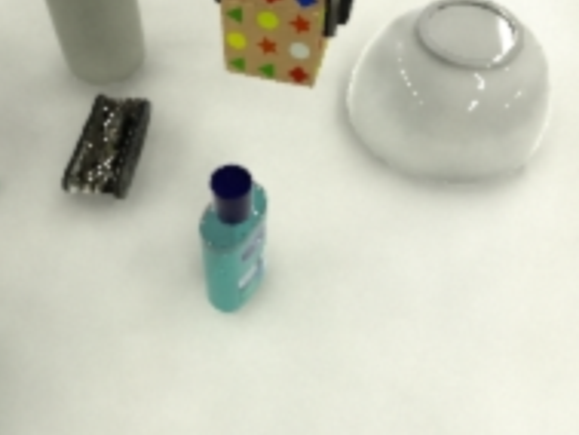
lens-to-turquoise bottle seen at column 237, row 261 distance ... 38 cm.
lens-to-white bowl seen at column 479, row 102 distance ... 45 cm.
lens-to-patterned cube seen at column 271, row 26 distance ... 34 cm.
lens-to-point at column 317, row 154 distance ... 50 cm.
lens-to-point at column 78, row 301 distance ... 43 cm.
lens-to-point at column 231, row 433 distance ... 39 cm.
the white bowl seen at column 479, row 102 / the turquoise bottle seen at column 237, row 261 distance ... 20 cm.
